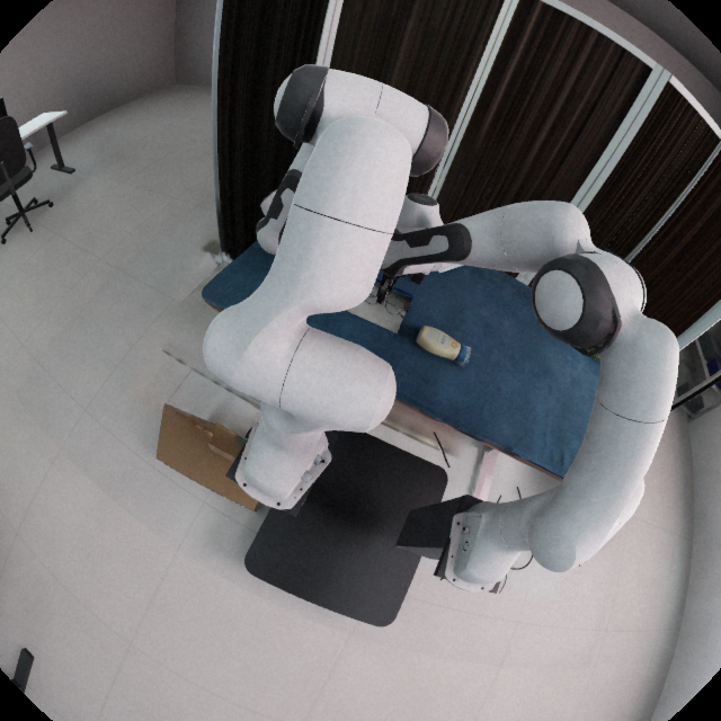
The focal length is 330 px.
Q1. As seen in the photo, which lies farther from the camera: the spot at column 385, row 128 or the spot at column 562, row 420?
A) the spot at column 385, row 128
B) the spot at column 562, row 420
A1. B)

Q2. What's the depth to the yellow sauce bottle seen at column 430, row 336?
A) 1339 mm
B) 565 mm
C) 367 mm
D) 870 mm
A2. D)

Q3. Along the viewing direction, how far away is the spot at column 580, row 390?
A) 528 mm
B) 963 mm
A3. B)

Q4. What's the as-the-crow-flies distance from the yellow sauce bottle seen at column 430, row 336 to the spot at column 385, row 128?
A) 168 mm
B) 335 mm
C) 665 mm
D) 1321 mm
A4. C)

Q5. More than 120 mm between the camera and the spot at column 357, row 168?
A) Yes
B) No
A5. A)

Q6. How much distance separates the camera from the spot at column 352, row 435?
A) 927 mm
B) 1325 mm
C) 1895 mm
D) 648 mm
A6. B)

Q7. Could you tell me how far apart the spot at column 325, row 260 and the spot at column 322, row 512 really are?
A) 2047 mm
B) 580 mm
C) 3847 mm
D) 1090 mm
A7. D)

